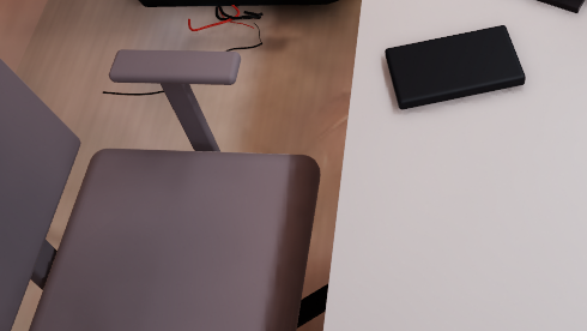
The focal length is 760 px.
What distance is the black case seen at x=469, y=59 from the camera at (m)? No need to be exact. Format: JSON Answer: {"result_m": 1.3}
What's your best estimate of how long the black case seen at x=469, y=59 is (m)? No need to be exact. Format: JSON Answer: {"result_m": 0.2}
